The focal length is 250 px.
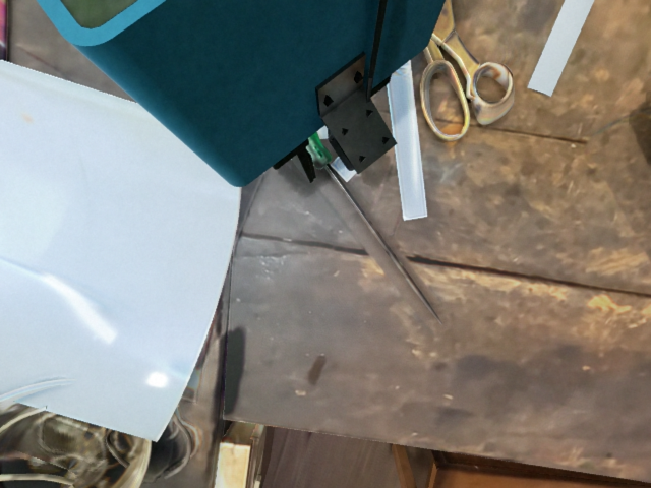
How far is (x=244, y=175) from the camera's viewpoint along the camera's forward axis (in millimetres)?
125

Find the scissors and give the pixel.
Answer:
(486, 112)

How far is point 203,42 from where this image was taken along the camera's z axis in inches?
2.56

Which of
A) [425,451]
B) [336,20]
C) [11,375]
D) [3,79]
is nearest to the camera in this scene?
[336,20]

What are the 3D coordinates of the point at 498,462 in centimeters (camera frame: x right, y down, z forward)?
(64.1, 80.6, 91.4)

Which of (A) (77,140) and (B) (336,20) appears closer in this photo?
(B) (336,20)

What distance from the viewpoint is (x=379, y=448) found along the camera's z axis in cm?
139.3

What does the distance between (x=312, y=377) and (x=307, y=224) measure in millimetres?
173

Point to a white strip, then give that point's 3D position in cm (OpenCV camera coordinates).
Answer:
(541, 75), at (19.3, -15.0, 22.1)

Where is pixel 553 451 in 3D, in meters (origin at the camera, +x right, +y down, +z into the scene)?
(0.267, 0.243, 0.289)

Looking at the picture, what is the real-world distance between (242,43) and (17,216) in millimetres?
340

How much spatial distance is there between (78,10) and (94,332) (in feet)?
0.996

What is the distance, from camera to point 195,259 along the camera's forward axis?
0.253 metres

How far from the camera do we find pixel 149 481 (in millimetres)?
306

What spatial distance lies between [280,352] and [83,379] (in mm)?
190

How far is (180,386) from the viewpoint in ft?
0.838

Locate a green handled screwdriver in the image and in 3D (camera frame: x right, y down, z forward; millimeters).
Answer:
[318,149], at (-6, -83, 219)

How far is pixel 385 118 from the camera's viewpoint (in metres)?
0.231

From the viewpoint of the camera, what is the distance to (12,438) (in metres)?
0.242

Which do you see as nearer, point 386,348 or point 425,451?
point 386,348
